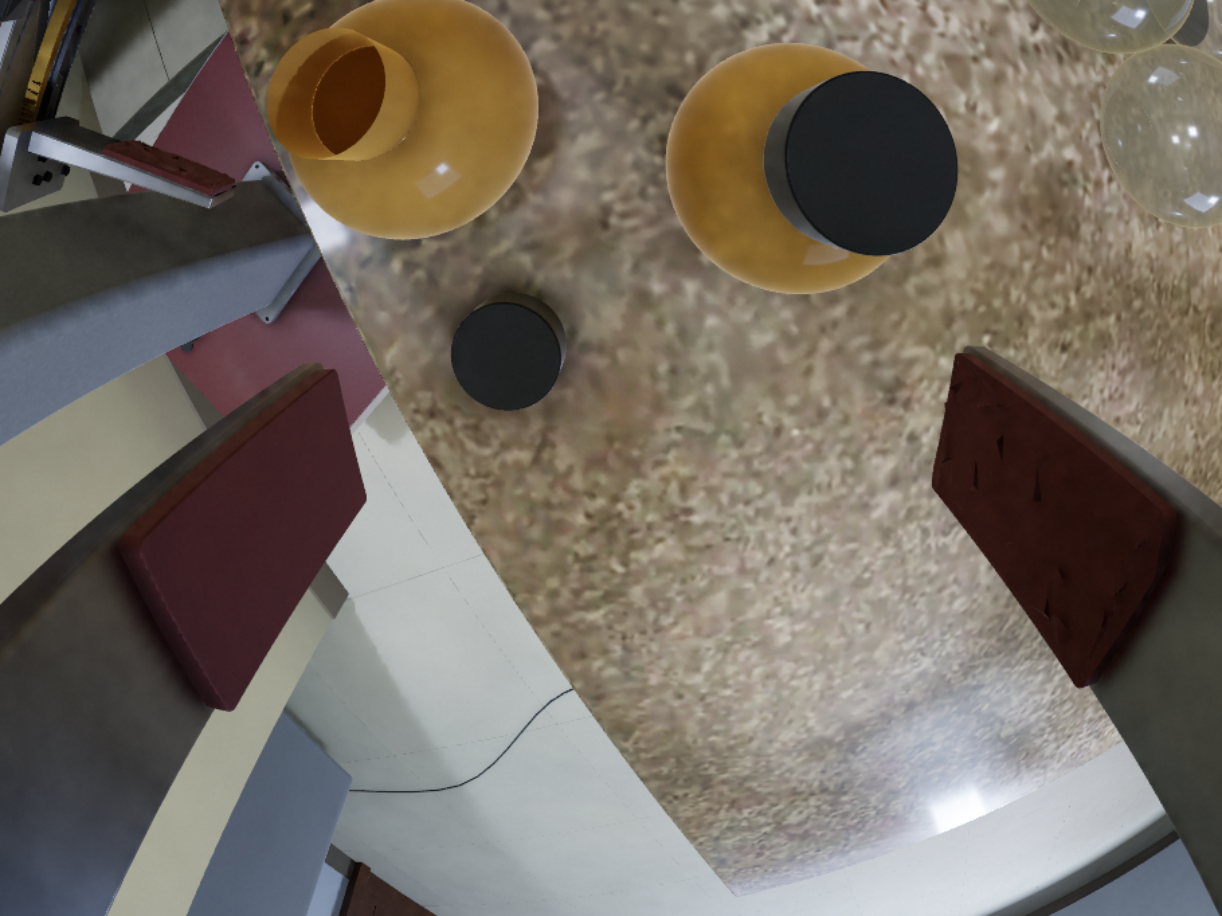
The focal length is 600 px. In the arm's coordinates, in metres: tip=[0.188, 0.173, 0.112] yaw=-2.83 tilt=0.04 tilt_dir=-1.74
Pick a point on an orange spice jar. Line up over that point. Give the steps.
Orange spice jar: pixel (390, 73)
Spot straight below the gripper: (632, 270)
Error right in the image ≈ -0.053 m
Error up in the image ≈ 0.062 m
Image right, in the arm's axes = (cos(yaw), sin(yaw)) = (cos(-2.83), sin(-2.83)) = (-0.952, -0.307)
Image up, in the arm's axes = (-sin(yaw), cos(yaw)) = (0.307, -0.952)
Move = error right * image right + error up * image up = -0.053 * (-0.952, -0.307) + 0.062 * (0.307, -0.952) = (0.069, -0.043) m
Goal = tip + move = (0.188, 0.173) + (0.069, -0.043) = (0.257, 0.130) m
Distance to move = sqrt(0.069^2 + (-0.043)^2) = 0.081 m
Lined up before the move (within 0.02 m)? 0.081 >= 0.02, so no
